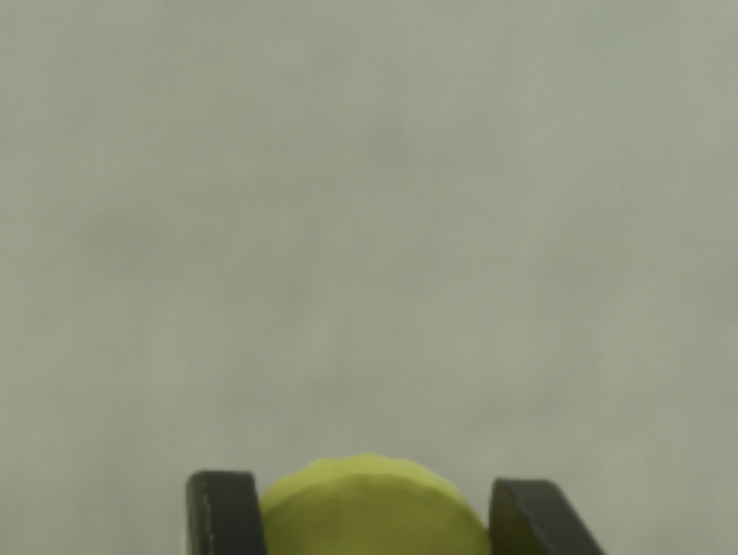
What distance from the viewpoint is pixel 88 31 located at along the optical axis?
31.0cm

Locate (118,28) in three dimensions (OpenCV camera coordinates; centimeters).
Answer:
(-5.3, -5.2, 31.1)

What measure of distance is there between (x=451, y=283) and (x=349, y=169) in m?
0.04

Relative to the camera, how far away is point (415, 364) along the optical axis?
0.34m

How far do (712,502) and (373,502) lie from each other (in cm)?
21.5

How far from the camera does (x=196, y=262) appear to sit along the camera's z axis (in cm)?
33.0

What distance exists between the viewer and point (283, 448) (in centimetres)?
34.8

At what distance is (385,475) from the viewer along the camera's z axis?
168mm

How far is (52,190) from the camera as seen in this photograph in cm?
32.0

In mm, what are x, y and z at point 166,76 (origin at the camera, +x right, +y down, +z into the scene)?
(-43, -43, 315)

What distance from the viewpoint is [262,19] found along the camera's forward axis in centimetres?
31.4

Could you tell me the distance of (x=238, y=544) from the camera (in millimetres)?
147

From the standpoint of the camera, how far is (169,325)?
13.15 inches

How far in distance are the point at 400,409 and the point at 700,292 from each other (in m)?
0.07

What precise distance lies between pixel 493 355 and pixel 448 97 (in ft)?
0.20

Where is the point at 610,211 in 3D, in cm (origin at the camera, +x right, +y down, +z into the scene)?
(5.3, -1.4, 33.7)
